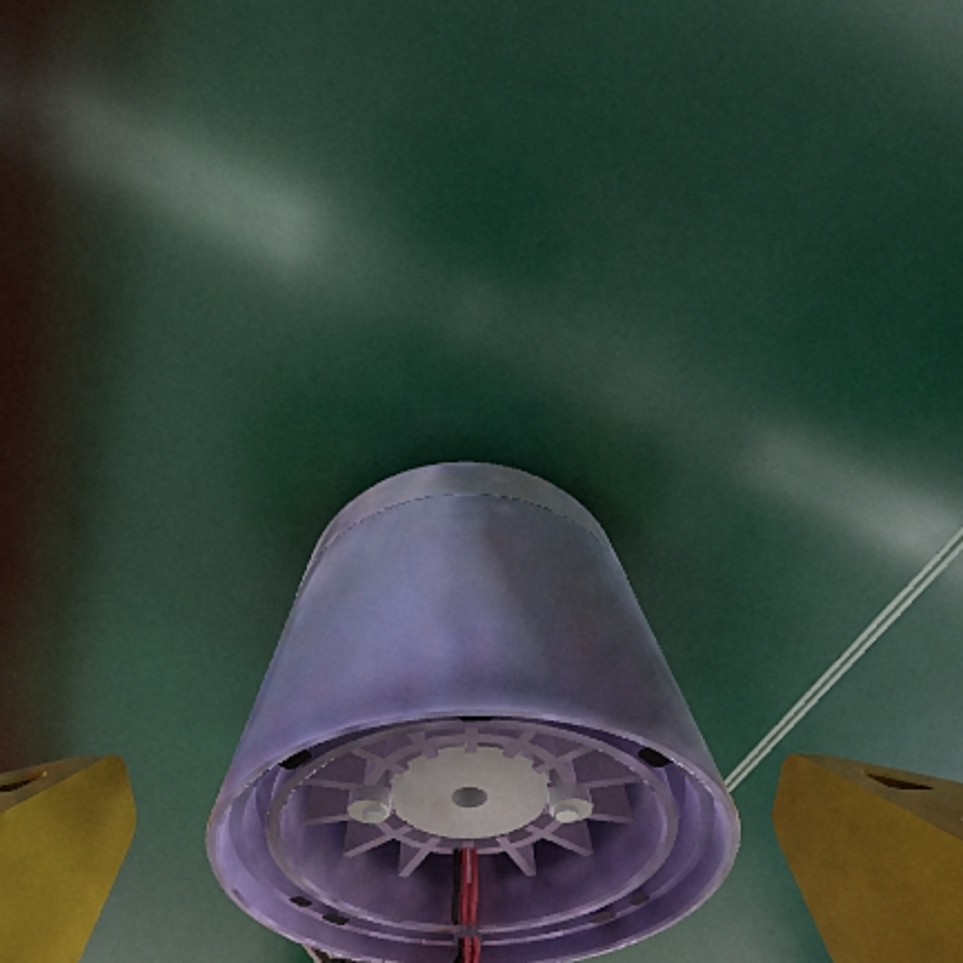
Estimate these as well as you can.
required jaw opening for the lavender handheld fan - 7 cm
